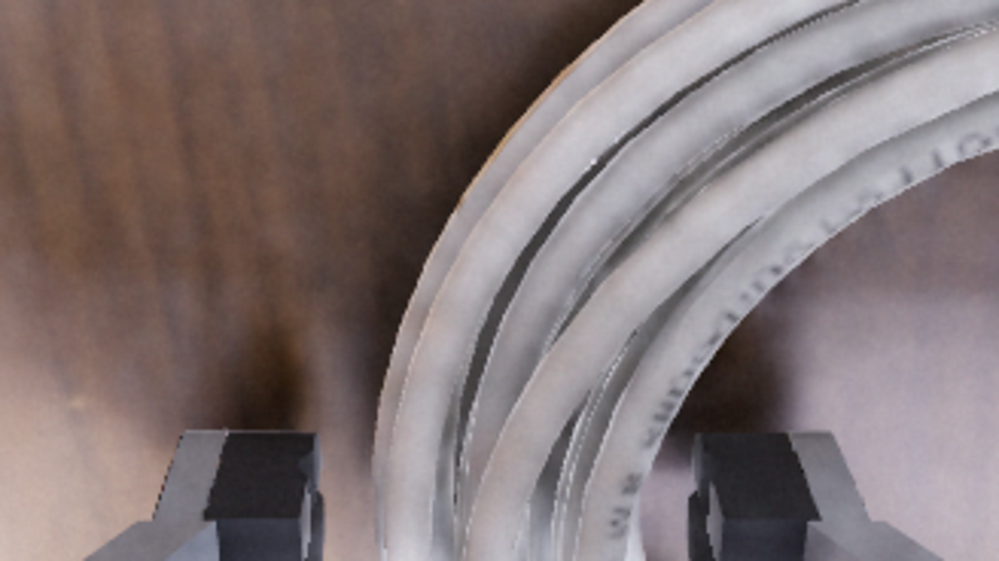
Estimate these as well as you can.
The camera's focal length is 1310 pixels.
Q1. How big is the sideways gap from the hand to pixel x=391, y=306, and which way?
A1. Left: 0.013 metres.

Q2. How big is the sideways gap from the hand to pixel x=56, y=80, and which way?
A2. Left: 0.046 metres.

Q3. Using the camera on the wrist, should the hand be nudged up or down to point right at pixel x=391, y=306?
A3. Up.

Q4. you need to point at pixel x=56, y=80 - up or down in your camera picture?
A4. Up.

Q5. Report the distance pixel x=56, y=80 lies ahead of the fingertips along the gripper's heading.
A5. 0.005 metres.

